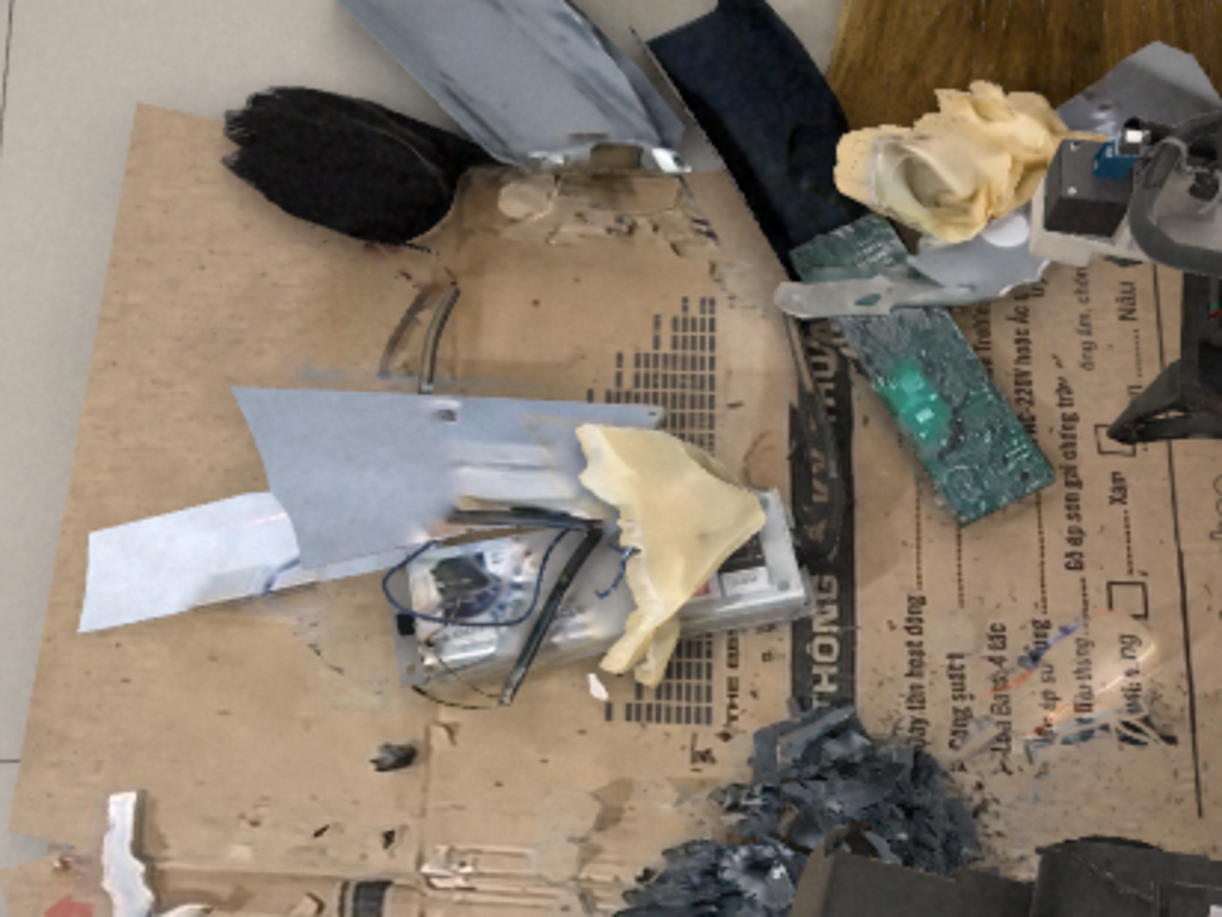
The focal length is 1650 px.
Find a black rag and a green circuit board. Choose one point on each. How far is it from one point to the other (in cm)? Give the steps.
Black rag: pixel (384, 158), depth ~ 104.2 cm
Green circuit board: pixel (929, 405), depth ~ 99.9 cm
Gap in the image plane ~ 36.9 cm
Depth gap = 104.2 - 99.9 = 4.3 cm
Distance = sqrt(gap in the image plane**2 + depth gap**2) = sqrt(36.9**2 + 4.3**2) = 37.1 cm
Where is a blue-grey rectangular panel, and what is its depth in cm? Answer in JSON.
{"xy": [496, 10], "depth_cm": 111.3}
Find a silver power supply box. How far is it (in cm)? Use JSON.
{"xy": [748, 574], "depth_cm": 94.4}
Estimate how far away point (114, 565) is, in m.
0.992
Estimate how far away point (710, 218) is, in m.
1.057
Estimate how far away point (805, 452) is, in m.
1.004
